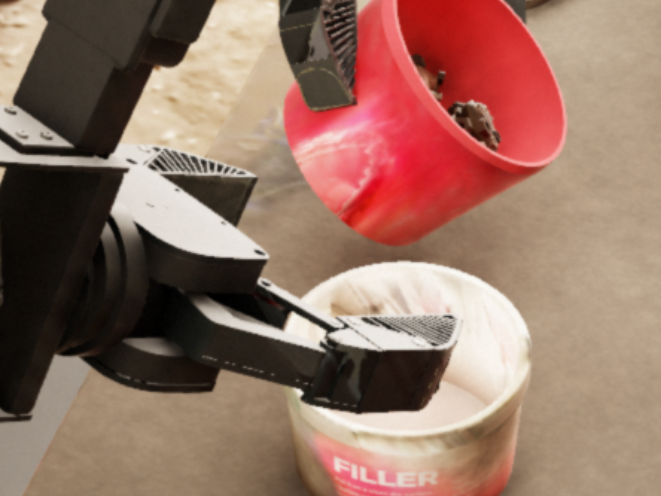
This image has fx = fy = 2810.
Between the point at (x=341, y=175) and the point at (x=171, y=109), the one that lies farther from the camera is the point at (x=171, y=109).
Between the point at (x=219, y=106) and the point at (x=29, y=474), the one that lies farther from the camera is the point at (x=219, y=106).
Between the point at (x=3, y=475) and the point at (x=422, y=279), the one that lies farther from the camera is the point at (x=3, y=475).
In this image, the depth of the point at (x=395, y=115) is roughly 1.24 metres.
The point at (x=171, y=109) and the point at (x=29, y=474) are 0.81 metres apart.
